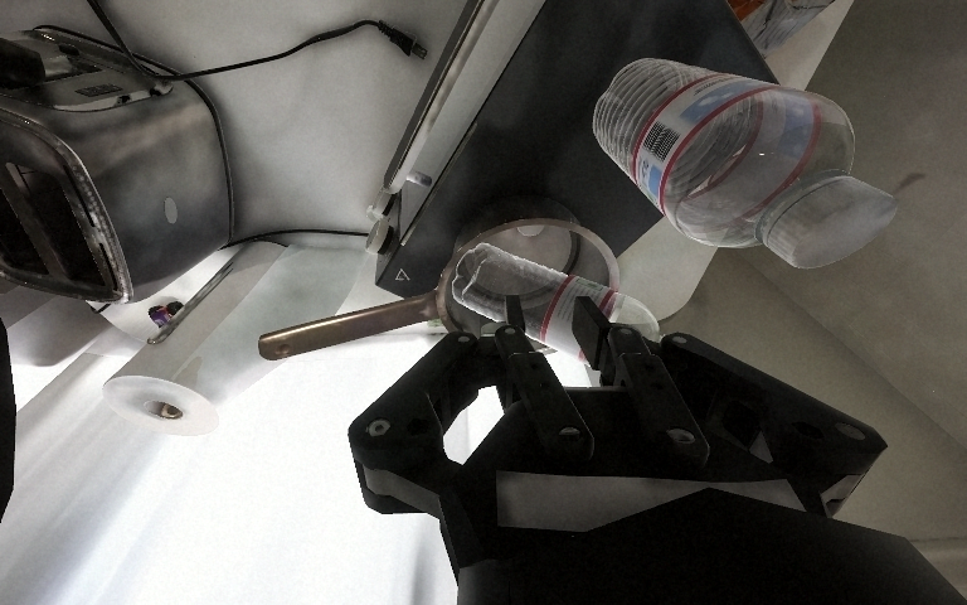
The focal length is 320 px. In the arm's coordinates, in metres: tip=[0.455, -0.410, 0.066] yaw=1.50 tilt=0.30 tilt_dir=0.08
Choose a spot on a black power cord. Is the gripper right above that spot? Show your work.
Black power cord: at (403, 37)
Spot straight below the gripper: (513, 197)
Error right in the image ≈ -0.107 m
Error up in the image ≈ 0.105 m
Image right, in the arm's axes = (cos(yaw), sin(yaw)) = (cos(1.50), sin(1.50)) = (0.071, 0.997)
Image up, in the arm's axes = (-sin(yaw), cos(yaw)) = (-0.997, 0.071)
Move = error right * image right + error up * image up = -0.107 * (0.071, 0.997) + 0.105 * (-0.997, 0.071) = (-0.112, -0.099) m
Goal = tip + move = (0.455, -0.410) + (-0.112, -0.099) = (0.343, -0.509) m
Distance to move = sqrt((-0.112)^2 + (-0.099)^2) = 0.149 m
Lined up (within 0.02 m)? 0.149 >= 0.02, so no
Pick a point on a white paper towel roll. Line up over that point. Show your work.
White paper towel roll: at (208, 385)
Spot straight below the gripper: (513, 197)
Error right in the image ≈ -0.340 m
Error up in the image ≈ -0.188 m
Image right, in the arm's axes = (cos(yaw), sin(yaw)) = (cos(1.50), sin(1.50)) = (0.071, 0.997)
Image up, in the arm's axes = (-sin(yaw), cos(yaw)) = (-0.997, 0.071)
Move = error right * image right + error up * image up = -0.340 * (0.071, 0.997) + (-0.188) * (-0.997, 0.071) = (0.163, -0.352) m
Goal = tip + move = (0.455, -0.410) + (0.163, -0.352) = (0.618, -0.762) m
Distance to move = sqrt(0.163^2 + (-0.352)^2) = 0.388 m
Lined up to begin with (within 0.02 m)? 0.388 >= 0.02, so no
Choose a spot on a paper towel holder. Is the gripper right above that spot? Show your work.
Paper towel holder: at (150, 342)
Spot straight below the gripper: (513, 197)
Error right in the image ≈ -0.397 m
Error up in the image ≈ -0.147 m
Image right, in the arm's axes = (cos(yaw), sin(yaw)) = (cos(1.50), sin(1.50)) = (0.071, 0.997)
Image up, in the arm's axes = (-sin(yaw), cos(yaw)) = (-0.997, 0.071)
Move = error right * image right + error up * image up = -0.397 * (0.071, 0.997) + (-0.147) * (-0.997, 0.071) = (0.118, -0.406) m
Goal = tip + move = (0.455, -0.410) + (0.118, -0.406) = (0.573, -0.816) m
Distance to move = sqrt(0.118^2 + (-0.406)^2) = 0.423 m
Lined up (within 0.02 m)? 0.423 >= 0.02, so no
